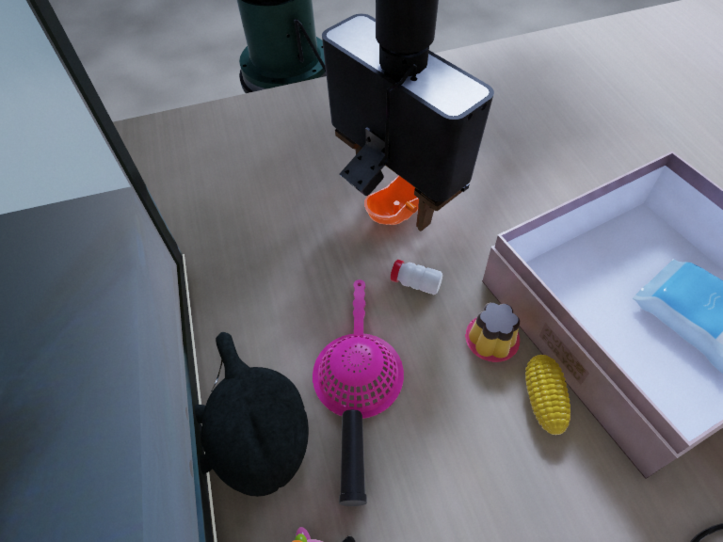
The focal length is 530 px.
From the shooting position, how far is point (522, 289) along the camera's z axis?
43.0 cm

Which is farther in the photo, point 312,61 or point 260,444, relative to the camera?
point 312,61

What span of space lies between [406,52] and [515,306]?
0.23m

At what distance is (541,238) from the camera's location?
47.5cm

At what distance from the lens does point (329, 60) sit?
1.386 ft

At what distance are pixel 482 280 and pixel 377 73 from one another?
21.0 centimetres

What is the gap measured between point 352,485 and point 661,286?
30.1cm

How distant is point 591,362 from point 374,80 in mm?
262

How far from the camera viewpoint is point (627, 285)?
477 millimetres

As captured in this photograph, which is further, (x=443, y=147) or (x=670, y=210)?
(x=670, y=210)

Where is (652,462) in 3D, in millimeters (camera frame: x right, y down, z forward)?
(203, 134, 369)

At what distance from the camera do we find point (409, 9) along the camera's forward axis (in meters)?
0.34

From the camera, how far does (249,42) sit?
73.9 centimetres

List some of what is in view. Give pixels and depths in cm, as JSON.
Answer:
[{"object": "yellow pudding toy", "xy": [491, 331], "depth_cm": 41.8}, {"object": "white toy bottle", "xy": [429, 280], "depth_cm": 46.8}, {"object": "pink toy strainer", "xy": [363, 341], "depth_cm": 42.7}, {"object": "black tube", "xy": [355, 457], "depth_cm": 38.5}, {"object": "yellow toy corn", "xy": [545, 385], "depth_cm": 40.1}]

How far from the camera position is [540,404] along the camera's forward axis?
397 mm

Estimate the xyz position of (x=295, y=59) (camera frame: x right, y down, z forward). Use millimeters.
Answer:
(-93, -298, 745)

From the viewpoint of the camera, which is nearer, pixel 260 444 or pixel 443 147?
pixel 260 444

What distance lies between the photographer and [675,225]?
50.9 cm
